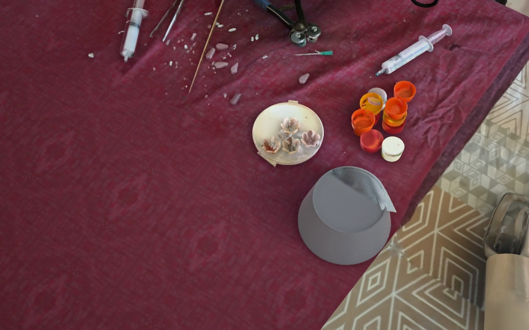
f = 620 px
Prompt: Planning a pinch grasp on the orange cap seen at <401, 106>: how wide is it? Reply in plain English.
Response: 29 millimeters or so.

Prompt: To grasp the white cap seen at <391, 148>, what opening width is needed? Reply in plain English.
Response: Best guess: 28 millimeters.

Prompt: teleop here, will the grey plastic tub fit between the pads at 160 millimeters open?
Response: Yes

Prompt: How far off is the pliers seen at <305, 27> from the syringe seen at <435, 37>? Reply in plain English.
Response: Straight line: 189 millimeters.

